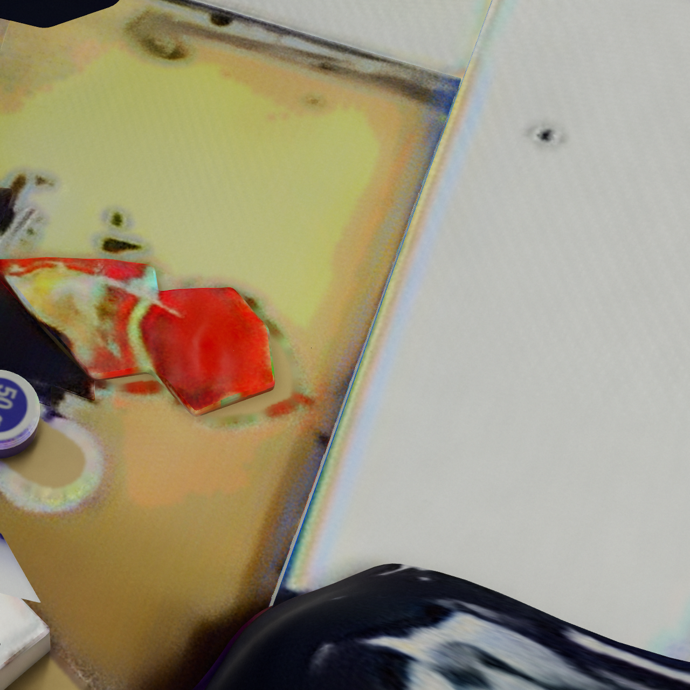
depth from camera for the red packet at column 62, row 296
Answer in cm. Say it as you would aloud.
one hundred ninety-one centimetres
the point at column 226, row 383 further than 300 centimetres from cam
no
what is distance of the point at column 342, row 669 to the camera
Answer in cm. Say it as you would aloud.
one hundred sixty-seven centimetres
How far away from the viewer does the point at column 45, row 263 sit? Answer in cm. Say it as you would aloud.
one hundred ninety-three centimetres
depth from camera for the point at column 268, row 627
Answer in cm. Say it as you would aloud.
one hundred seventy-six centimetres
